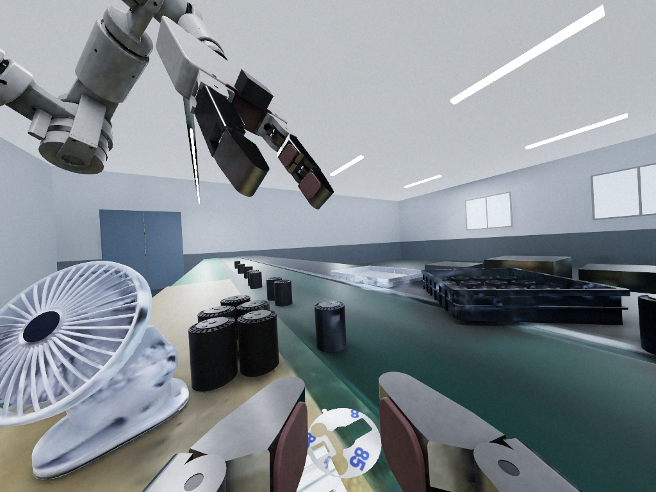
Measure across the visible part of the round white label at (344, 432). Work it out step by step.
Real span ≈ 3.8 cm
Opposite edges: (344, 408), (344, 477)
Span in pixels = 477 - 408 = 69 px
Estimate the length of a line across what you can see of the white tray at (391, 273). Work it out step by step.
Real span ≈ 47.1 cm
Opposite edges: (330, 272), (420, 280)
Span in pixels = √((420 - 330)² + (280 - 272)²) = 90 px
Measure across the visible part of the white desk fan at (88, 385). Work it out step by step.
Real span ≈ 19.4 cm
Opposite edges: (37, 281), (119, 446)
Span in pixels = √((119 - 37)² + (446 - 281)²) = 184 px
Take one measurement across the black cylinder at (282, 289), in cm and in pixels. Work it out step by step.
Real span ≈ 8.9 cm
Opposite edges: (282, 279), (283, 306)
Span in pixels = √((283 - 282)² + (306 - 279)²) = 27 px
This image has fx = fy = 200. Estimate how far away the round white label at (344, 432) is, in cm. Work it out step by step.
Depth = focal length × real span / span in pixels = 200 × 3.8 / 69 = 11.0 cm
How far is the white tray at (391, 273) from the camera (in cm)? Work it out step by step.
Depth = focal length × real span / span in pixels = 200 × 47.1 / 90 = 104.7 cm
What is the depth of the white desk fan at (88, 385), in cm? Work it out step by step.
Depth = focal length × real span / span in pixels = 200 × 19.4 / 184 = 21.1 cm
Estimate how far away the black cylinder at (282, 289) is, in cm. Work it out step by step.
Depth = focal length × real span / span in pixels = 200 × 8.9 / 27 = 65.9 cm
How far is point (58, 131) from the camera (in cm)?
38.6
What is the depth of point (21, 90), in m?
0.34
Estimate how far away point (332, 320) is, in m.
0.37
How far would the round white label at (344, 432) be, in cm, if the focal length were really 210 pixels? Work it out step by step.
Depth = focal length × real span / span in pixels = 210 × 3.8 / 69 = 11.6 cm
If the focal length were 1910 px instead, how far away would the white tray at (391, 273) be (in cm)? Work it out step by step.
Depth = focal length × real span / span in pixels = 1910 × 47.1 / 90 = 999.6 cm
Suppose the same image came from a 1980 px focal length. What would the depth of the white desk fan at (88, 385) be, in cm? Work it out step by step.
Depth = focal length × real span / span in pixels = 1980 × 19.4 / 184 = 208.8 cm
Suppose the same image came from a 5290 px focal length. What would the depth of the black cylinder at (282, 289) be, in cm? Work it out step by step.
Depth = focal length × real span / span in pixels = 5290 × 8.9 / 27 = 1743.7 cm
